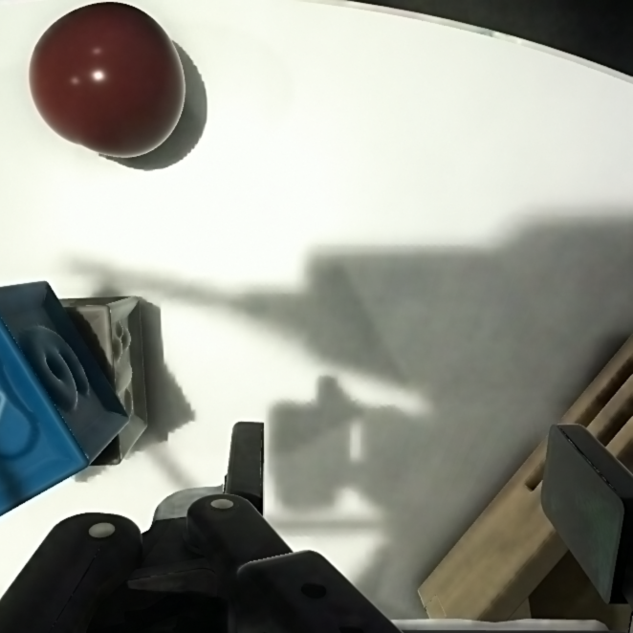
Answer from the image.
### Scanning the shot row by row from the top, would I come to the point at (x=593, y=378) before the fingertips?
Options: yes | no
yes

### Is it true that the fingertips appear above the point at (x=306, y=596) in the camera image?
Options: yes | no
yes

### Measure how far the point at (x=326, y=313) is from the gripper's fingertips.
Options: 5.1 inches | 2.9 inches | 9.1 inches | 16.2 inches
5.1 inches

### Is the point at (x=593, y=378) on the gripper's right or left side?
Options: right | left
right

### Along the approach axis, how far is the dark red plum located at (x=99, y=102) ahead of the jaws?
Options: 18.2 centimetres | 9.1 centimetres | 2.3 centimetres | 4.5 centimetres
9.1 centimetres

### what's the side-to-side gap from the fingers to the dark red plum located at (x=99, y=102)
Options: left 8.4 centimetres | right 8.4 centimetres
left 8.4 centimetres

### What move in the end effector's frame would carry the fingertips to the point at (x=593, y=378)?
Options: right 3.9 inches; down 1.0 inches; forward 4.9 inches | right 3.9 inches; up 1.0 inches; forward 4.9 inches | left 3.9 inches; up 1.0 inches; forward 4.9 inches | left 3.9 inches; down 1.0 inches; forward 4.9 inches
right 3.9 inches; down 1.0 inches; forward 4.9 inches

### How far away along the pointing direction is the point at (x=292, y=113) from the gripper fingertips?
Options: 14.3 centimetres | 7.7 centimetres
14.3 centimetres

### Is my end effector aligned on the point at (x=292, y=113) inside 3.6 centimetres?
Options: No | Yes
No

